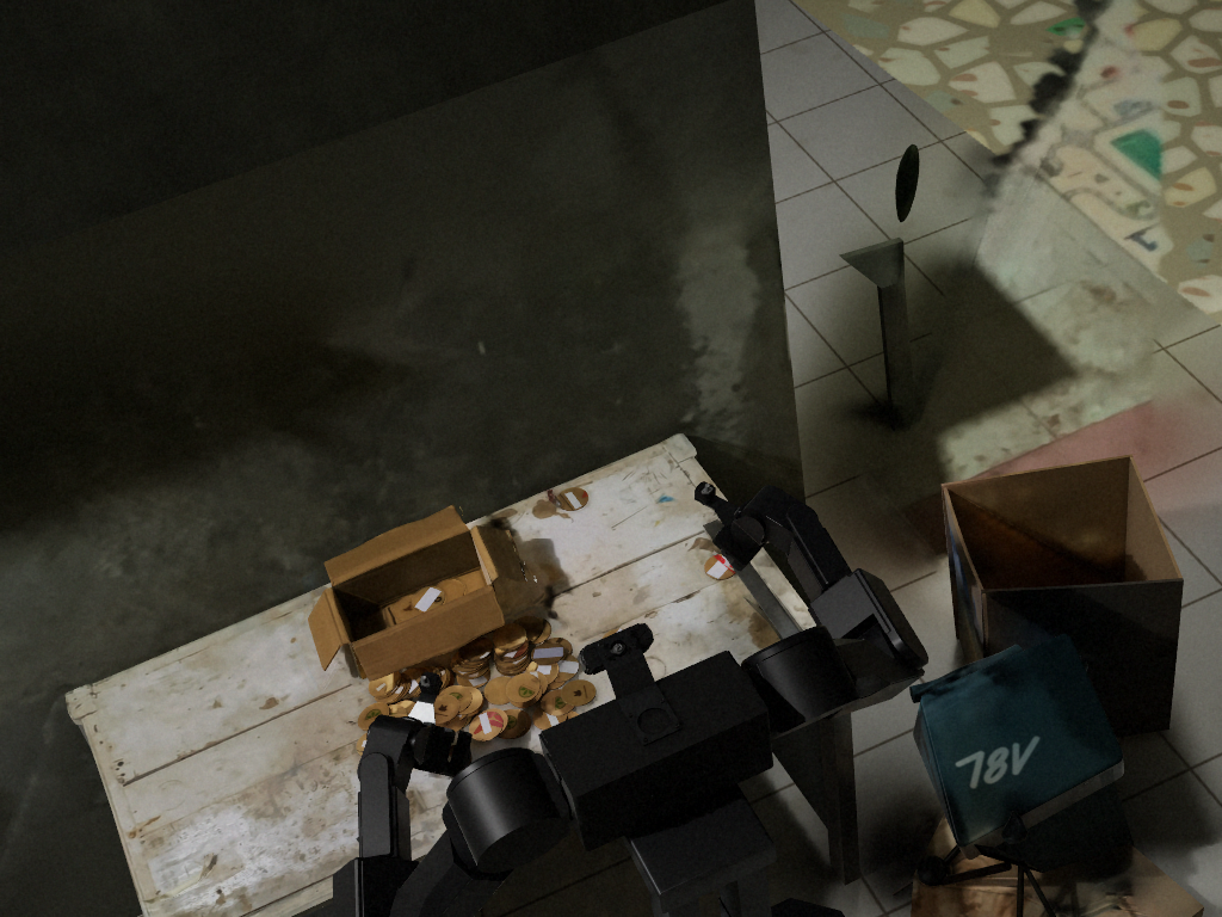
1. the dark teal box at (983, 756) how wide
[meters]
0.31 m
